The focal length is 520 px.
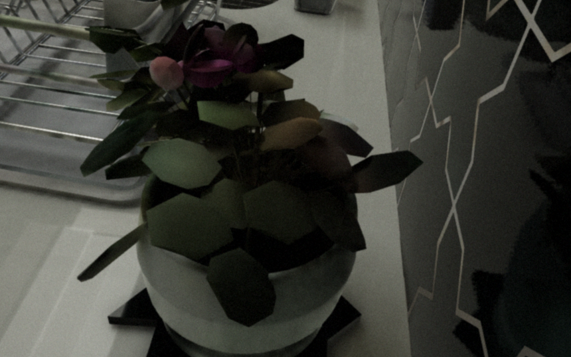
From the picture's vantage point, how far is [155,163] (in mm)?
234

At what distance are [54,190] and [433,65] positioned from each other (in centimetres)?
29.8

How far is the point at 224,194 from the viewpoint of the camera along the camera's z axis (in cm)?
23.7

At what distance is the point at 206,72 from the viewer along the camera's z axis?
0.235 metres

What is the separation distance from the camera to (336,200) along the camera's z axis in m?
0.246

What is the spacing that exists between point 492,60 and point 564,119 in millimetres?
85

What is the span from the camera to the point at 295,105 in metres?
0.247

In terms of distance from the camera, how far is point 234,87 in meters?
0.263

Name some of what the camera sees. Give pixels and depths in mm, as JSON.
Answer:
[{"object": "metal dish rack", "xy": [66, 29], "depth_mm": 345}, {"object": "small plant", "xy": [247, 234], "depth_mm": 265}]

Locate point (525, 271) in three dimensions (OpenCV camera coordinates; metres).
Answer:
(0.088, 0.034, 0.188)

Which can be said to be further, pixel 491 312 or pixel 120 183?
pixel 120 183

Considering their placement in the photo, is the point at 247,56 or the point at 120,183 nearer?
the point at 247,56

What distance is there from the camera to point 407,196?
0.396 meters

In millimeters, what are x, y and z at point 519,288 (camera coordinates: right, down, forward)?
(87, 41, 191)

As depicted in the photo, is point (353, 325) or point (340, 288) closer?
point (340, 288)

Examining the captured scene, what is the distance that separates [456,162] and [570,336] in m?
0.145

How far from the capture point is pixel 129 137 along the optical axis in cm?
24.3

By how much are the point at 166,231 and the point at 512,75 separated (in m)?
0.163
